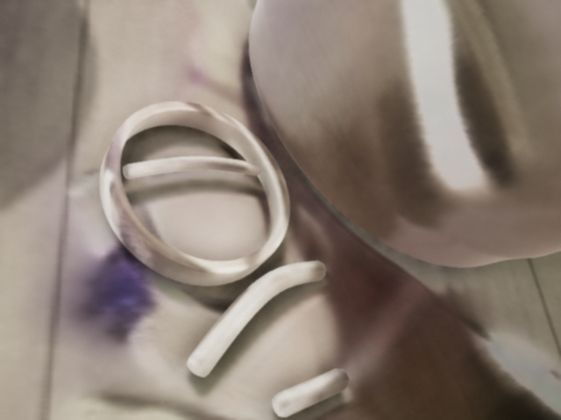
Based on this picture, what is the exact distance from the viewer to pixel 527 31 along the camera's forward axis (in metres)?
0.152

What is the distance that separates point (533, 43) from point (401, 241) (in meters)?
0.112

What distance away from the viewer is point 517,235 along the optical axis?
215 mm

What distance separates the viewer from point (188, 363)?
0.619ft

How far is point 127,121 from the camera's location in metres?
0.215

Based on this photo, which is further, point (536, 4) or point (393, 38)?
point (393, 38)

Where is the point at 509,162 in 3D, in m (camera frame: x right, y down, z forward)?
(0.074, -0.015, 0.181)

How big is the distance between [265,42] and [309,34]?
0.042 metres

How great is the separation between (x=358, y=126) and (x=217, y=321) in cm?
8.7

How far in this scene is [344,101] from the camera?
0.205 meters

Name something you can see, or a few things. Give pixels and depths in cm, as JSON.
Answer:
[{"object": "white ring", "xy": [197, 116], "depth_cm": 23.8}, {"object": "white bent rod", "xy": [275, 285], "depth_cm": 21.2}]

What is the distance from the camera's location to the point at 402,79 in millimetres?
182

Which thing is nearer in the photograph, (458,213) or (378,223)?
(458,213)

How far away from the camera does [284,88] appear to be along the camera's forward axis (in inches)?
9.27

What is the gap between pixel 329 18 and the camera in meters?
0.195

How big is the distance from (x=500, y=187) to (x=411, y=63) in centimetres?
5.2

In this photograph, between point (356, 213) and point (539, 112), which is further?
point (356, 213)

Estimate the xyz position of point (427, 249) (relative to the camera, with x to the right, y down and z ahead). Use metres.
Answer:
(0.065, 0.018, 0.248)
